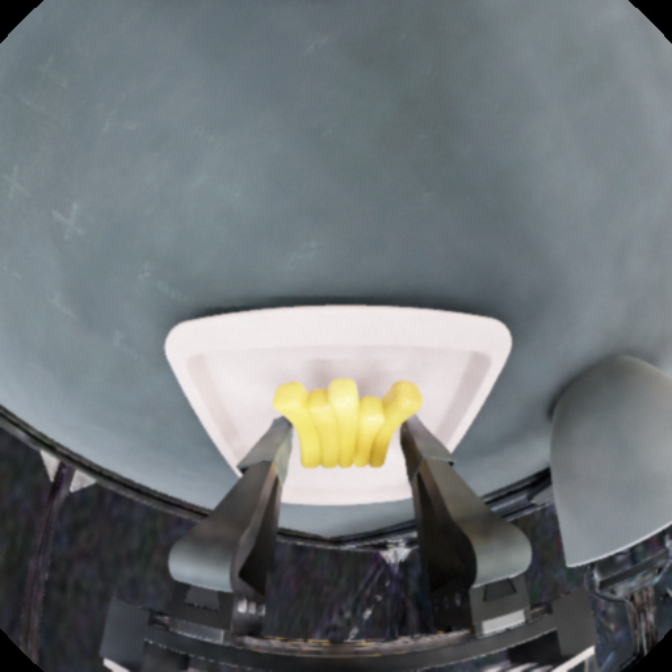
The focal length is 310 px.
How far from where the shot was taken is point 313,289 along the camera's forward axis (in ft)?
0.358

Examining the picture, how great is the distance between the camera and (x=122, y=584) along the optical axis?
217mm

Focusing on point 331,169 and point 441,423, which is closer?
point 331,169

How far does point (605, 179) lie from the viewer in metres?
0.072

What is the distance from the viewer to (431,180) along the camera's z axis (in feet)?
0.268

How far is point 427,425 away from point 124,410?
198 mm

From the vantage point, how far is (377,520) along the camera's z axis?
34.8 cm

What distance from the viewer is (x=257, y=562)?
0.094 meters

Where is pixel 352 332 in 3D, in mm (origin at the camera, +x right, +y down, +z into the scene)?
(6, -1, 107)

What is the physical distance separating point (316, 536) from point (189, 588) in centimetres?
43.8

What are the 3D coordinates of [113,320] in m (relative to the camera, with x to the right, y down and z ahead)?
(-0.103, -0.007, 0.116)

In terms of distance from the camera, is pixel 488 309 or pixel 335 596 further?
pixel 335 596

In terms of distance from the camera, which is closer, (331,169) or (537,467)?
(331,169)

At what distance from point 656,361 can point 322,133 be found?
286 mm

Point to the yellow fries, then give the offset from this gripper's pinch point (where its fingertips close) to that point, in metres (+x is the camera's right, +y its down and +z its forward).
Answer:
[352,427], offset (0.002, -0.003, -0.017)

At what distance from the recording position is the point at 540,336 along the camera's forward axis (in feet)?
0.419

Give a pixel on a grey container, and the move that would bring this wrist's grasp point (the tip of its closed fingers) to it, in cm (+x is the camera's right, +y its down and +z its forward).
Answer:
[624,415], offset (14.6, 0.3, -2.9)

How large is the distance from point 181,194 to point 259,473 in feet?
0.321

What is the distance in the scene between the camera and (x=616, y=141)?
0.061 meters
